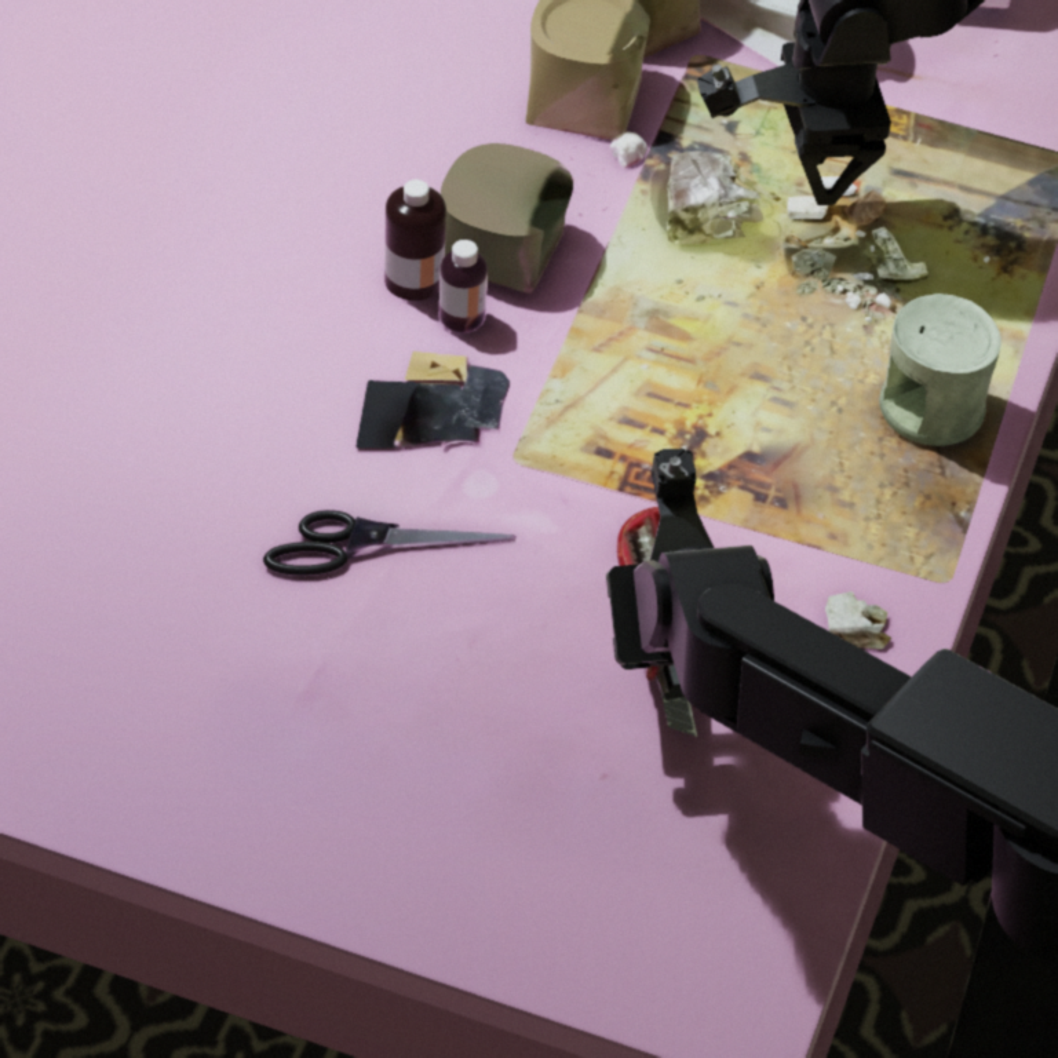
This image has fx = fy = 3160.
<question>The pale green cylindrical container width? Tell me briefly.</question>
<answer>Probably around 0.08 m.</answer>
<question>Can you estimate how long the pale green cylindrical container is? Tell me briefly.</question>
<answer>Best guess, 0.11 m.</answer>
